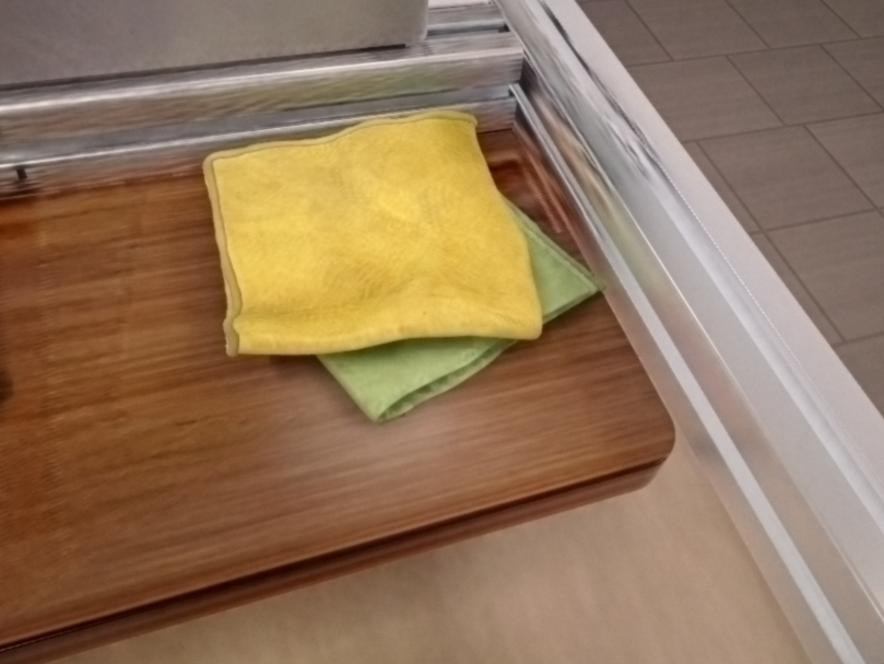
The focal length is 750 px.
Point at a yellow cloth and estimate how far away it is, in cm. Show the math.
Pixel: (429, 267)
Edges: (220, 258), (515, 220)
Span in the image = √((515 - 220)² + (258 - 220)²) = 297 px
True span ≈ 10.1 cm
Depth = focal length × true span / span in the image = 750 × 10.1 / 297 = 25.5 cm
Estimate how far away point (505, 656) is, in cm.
32.8
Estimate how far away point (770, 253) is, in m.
1.566
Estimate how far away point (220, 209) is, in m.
0.257
